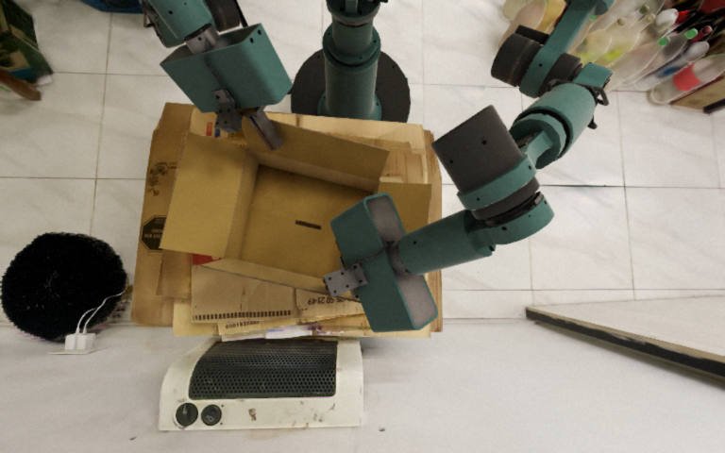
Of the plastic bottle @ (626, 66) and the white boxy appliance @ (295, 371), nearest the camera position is the white boxy appliance.
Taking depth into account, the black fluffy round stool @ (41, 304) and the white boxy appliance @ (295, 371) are 105.8 centimeters apart.
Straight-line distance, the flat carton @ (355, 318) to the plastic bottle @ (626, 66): 168.1 centimeters.
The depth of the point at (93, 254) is 111.4 centimeters.
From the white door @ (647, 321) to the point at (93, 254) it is 186.8 centimeters.
